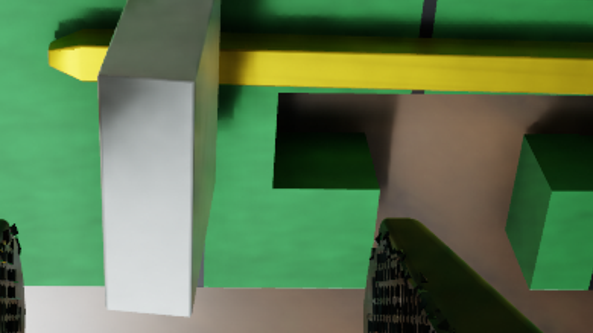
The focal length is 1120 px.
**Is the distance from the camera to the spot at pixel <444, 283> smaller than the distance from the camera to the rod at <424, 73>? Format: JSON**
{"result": true}

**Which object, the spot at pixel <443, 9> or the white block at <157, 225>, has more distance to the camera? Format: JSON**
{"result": "spot at pixel <443, 9>"}

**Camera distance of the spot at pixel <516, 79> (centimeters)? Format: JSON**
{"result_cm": 13.4}

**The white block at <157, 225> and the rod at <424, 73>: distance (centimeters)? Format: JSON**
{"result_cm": 4.1}

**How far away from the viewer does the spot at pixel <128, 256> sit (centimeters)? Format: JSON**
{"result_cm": 11.0}

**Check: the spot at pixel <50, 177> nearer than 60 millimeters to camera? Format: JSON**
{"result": false}

